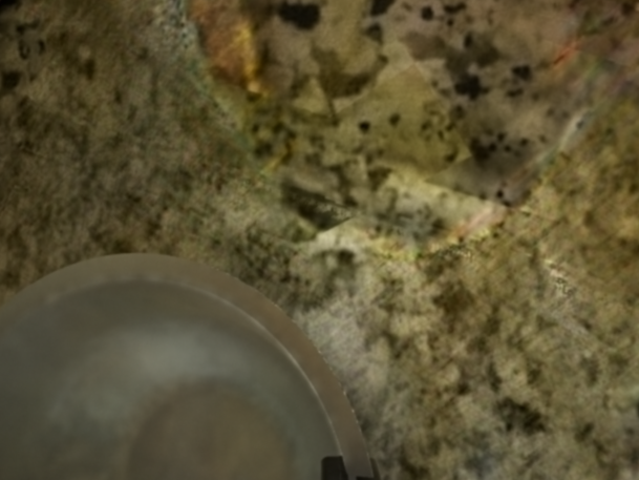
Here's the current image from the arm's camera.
The spot at (577, 153) from the spot at (297, 20), distance, in centimeters? No need to be exact. -> 11
The spot at (524, 113) from the spot at (510, 34), distance, in centimeters? No need to be exact. -> 3
The spot at (80, 62) from the spot at (523, 44), distance, in centimeters? No need to be exact. -> 16
Which one is closer to the lens, the spot at (577, 153) or the spot at (80, 62), in this image? -> spot at (577, 153)
